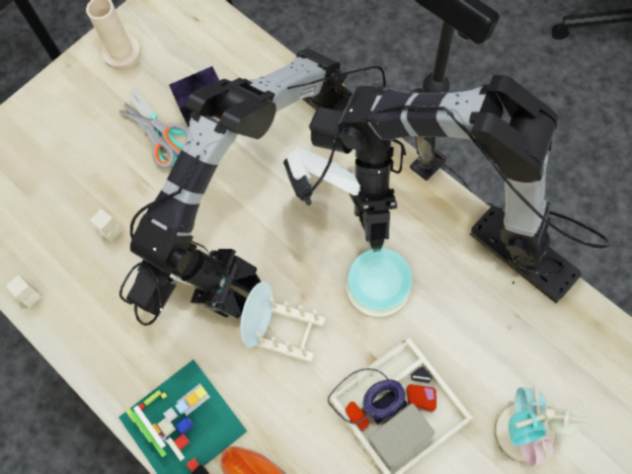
**distance from camera to the wooden dish rack at (282, 349)?
a. 0.36 meters b. 0.70 meters c. 1.37 meters d. 0.18 meters**
c

**How much extra depth does the wooden stand at (109, 31) have over the dark coiled cord at (393, 407)?
a. 0.10 meters b. 0.06 meters c. 0.26 meters d. 0.16 meters**
c

**distance from camera to the teal plate at (385, 277)?
a. 0.87 meters b. 1.41 meters**
b

**Distance, the dark coiled cord at (393, 407) to the teal plate at (385, 277)?
a. 0.40 meters b. 0.25 meters**
b

**Estimate the distance between the camera and pixel (478, 83).
a. 2.54 meters b. 4.05 meters**
a

**How far from the camera would you say the light blue plate at (252, 322) is?
a. 0.81 meters b. 1.34 meters**
b

